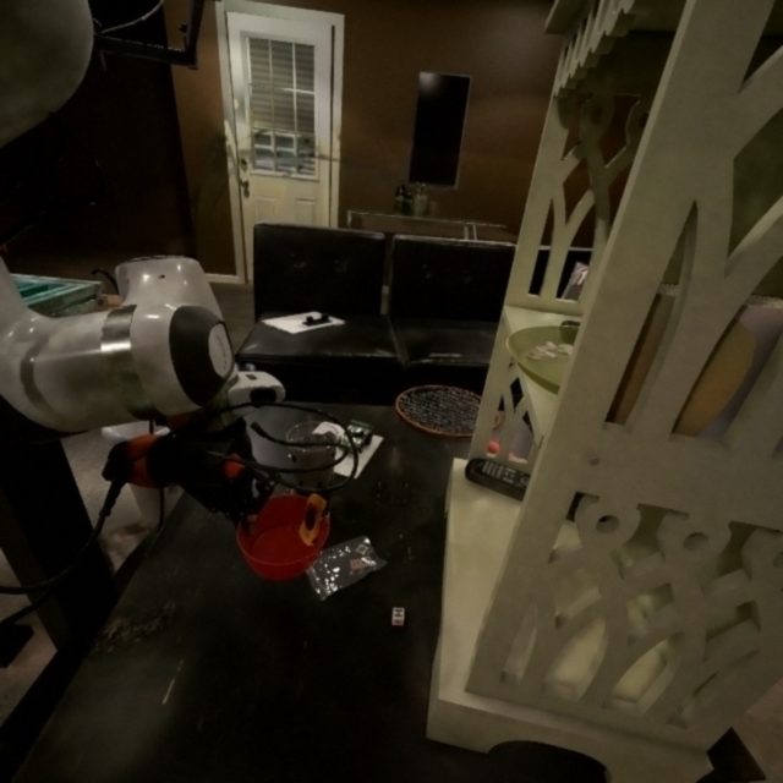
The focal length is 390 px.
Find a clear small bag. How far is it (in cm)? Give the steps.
Pixel: (343, 563)
Edges: (310, 581), (373, 548)
Apparent size = √((373 - 310)² + (581 - 548)²) = 71 px
Real size ≈ 10.9 cm
Distance from the camera = focal length · real size / apparent size = 390 · 10.9 / 71 = 59.9 cm
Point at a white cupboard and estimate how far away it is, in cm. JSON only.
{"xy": [679, 640], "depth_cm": 32.5}
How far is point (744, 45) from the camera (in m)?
0.16
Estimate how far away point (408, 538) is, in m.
0.68
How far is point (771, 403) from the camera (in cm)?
22.0
